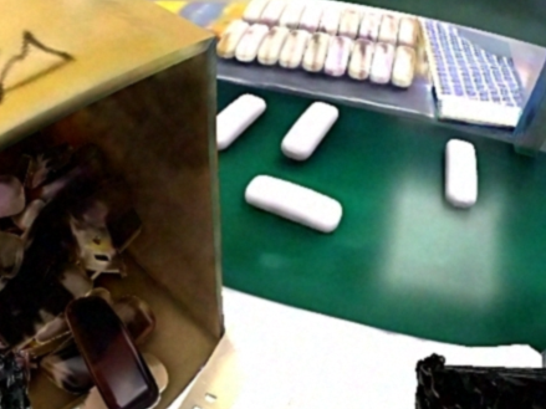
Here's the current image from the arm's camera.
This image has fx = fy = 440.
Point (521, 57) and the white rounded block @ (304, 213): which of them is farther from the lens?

point (521, 57)

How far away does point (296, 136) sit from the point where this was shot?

0.487m

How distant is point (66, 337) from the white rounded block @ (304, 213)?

0.243m

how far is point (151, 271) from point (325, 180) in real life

0.210m

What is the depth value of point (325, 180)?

0.473m

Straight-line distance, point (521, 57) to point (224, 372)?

0.706m

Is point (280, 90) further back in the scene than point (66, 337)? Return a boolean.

true

